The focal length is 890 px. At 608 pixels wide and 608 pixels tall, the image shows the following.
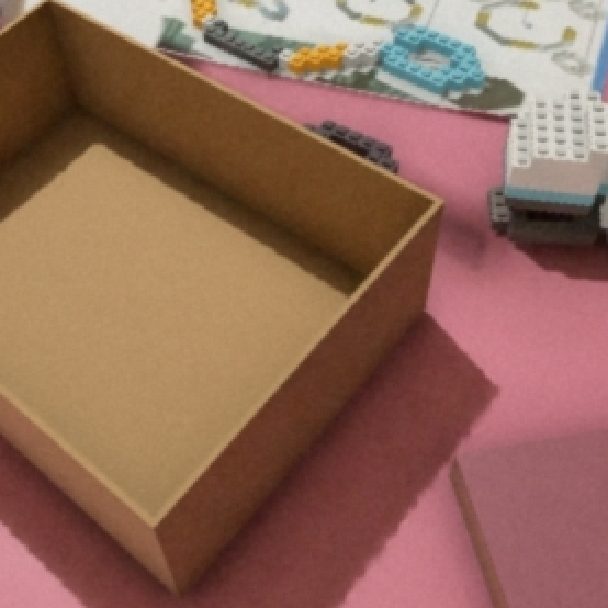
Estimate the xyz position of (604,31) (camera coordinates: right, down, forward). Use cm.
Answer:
(13.0, -12.0, 40.6)

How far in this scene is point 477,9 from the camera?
41.6 centimetres

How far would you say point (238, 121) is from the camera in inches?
12.36

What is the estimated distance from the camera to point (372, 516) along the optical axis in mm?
287

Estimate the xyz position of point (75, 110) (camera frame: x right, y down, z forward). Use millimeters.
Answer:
(-101, -86, 382)

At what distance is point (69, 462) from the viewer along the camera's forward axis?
24.1cm

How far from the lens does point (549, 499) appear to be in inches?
10.79

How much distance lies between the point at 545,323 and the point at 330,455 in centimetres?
9.0

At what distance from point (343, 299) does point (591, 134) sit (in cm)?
9.9

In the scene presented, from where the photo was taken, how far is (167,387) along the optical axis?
308 mm

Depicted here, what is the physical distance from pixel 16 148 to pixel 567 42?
9.60 inches

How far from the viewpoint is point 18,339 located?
0.32 m

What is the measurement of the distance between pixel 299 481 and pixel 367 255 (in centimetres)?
8.3

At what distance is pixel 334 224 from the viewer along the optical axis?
32.2 centimetres

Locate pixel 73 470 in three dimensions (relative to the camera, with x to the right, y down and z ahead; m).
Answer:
(-0.064, 0.046, 0.246)

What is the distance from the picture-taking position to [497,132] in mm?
375

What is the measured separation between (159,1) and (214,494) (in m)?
0.27
